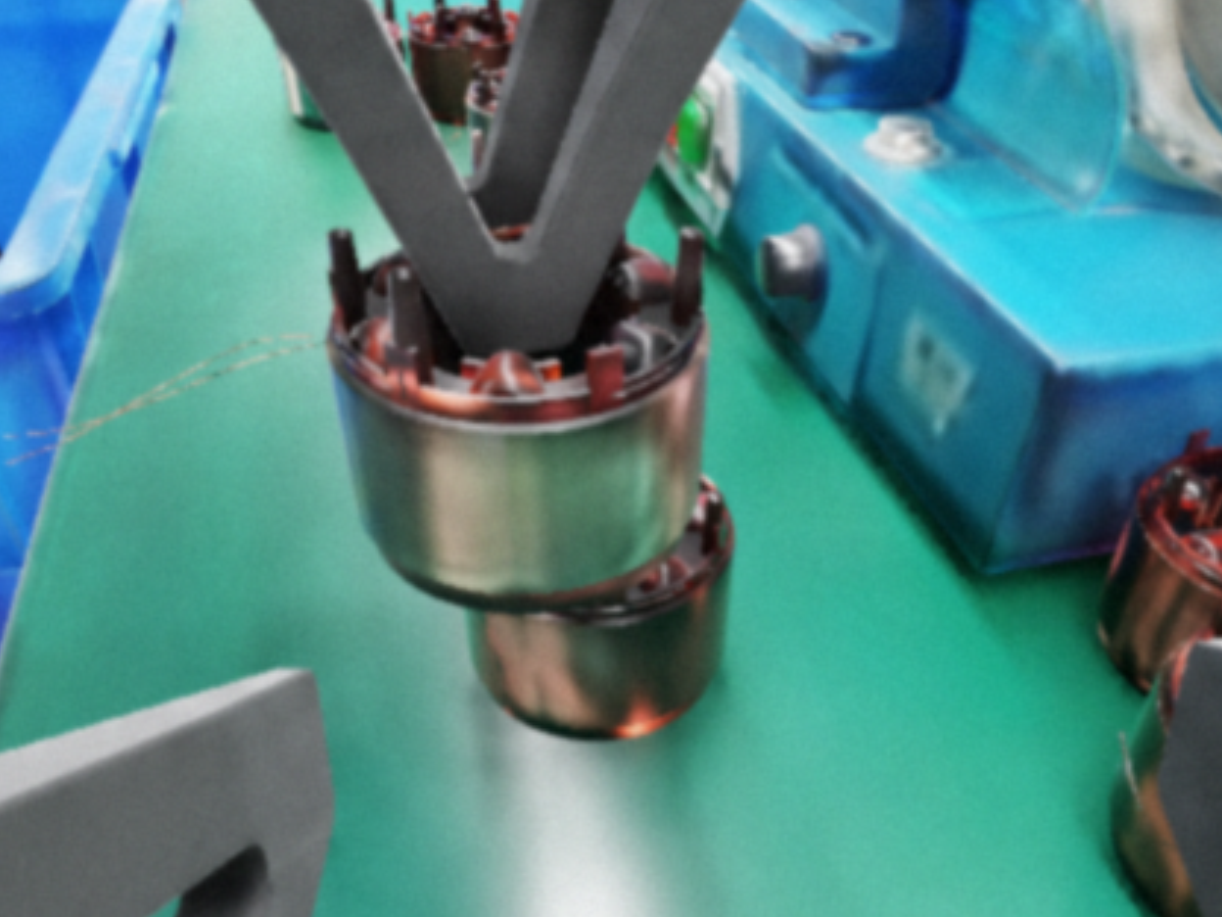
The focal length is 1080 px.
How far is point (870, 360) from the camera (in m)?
0.253
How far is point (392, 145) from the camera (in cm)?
11.8
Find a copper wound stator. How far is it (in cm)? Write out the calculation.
Position in the image: (474, 489)
Edge pixels: (338, 420), (704, 420)
Size in the image = 704 - 338 = 366 px
Actual size ≈ 4.5 cm
Distance from the camera = focal length * actual size / size in the image = 1080 * 4.5 / 366 = 13.3 cm
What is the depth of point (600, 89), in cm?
12.1
